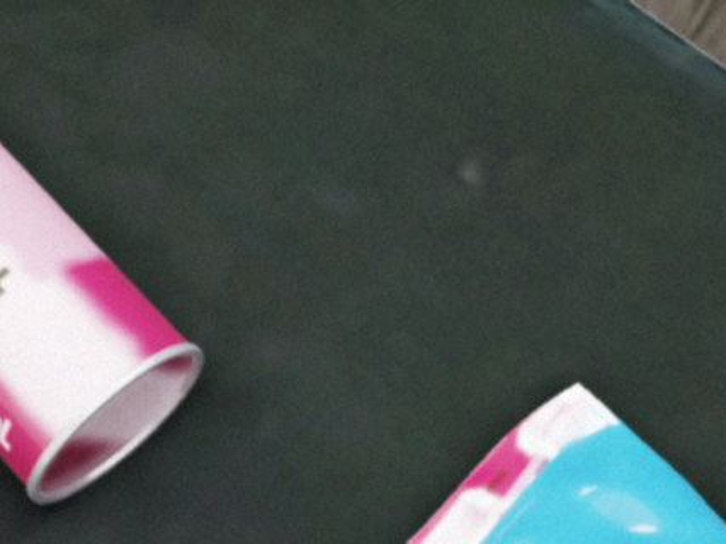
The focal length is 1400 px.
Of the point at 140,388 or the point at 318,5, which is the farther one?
the point at 318,5

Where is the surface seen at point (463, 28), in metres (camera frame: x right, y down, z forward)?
(0.032, -0.077, 0.443)

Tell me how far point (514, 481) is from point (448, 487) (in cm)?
2.1

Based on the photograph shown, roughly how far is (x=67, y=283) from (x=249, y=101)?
0.110 meters

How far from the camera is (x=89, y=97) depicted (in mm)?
411

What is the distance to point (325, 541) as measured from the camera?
364 millimetres

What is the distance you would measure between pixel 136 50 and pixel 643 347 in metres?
0.174

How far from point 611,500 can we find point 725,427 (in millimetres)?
59

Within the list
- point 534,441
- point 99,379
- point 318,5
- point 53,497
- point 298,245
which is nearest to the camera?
point 99,379

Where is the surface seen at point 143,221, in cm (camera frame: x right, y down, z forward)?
(-6.2, -1.4, 39.6)

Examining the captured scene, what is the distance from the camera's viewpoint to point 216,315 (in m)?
0.387

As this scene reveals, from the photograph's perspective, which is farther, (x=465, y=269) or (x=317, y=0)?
(x=317, y=0)

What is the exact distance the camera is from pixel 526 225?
0.415 metres

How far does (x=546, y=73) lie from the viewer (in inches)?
17.33

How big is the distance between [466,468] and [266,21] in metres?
0.152

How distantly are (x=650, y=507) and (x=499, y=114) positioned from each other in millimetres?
137

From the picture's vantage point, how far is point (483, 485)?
0.362 m

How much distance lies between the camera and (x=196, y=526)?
361mm

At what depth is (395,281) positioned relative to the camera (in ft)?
1.313

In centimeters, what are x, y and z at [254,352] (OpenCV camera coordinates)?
(-3.0, 2.2, 38.4)

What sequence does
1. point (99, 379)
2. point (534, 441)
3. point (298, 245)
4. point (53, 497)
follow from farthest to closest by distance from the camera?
point (298, 245)
point (534, 441)
point (53, 497)
point (99, 379)

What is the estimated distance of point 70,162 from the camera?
40.1cm

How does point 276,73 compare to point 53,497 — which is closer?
point 53,497
